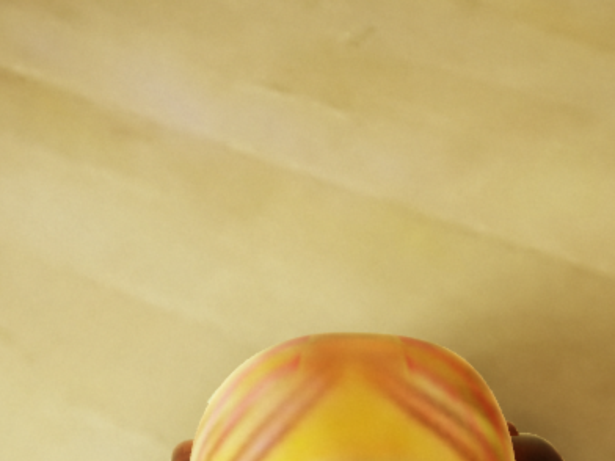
- What's the z-distance of pixel (320,383) from the camera? (in centimetres) A rough figure will do. Format: JSON
- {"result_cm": 15}
- Distance from camera to pixel (30,229): does it exceed 20 centimeters? Format: JSON
- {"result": true}
- Does pixel (399,294) appear closer to the camera than pixel (411,91) in this picture? Format: JSON
- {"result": true}
- I want to know how far pixel (63,91) is from the camera. (in centimetres) A rough figure will do. Format: JSON
- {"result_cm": 29}
- Where along the depth axis is pixel (502,60), counting from the camera? (in centimetres) A rough figure will do. Format: JSON
- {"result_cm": 27}
